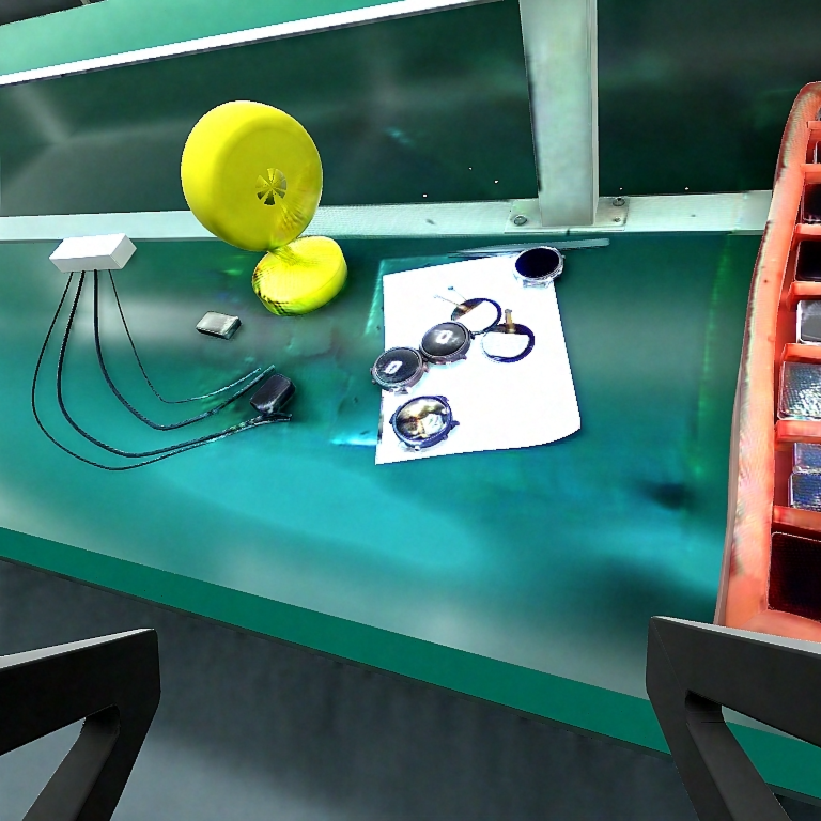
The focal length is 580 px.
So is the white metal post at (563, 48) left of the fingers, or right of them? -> It's right for the white metal post at (563, 48).
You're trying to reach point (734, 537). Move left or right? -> Going by the photo, right.
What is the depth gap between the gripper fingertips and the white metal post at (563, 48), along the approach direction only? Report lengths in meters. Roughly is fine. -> The white metal post at (563, 48): 0.34 meters.
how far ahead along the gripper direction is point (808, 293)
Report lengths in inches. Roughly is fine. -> Close to 11 inches.
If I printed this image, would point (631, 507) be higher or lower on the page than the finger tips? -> In the image, point (631, 507) appears higher than the finger tips.
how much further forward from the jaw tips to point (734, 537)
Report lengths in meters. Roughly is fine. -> Point (734, 537) is 0.20 meters ahead.
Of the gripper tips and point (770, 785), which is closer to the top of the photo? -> The gripper tips are nearer the top of the photo than point (770, 785).
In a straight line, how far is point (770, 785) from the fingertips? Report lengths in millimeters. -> 276 millimeters.
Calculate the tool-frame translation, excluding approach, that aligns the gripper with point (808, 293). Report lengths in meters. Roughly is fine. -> Move the gripper 0.27 meters right and 0.09 meters up.
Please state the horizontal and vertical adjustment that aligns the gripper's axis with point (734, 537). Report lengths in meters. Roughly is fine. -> The sideways and vertical offset from the gripper's axis to point (734, 537) is 0.17 meters right and 0.05 meters down.
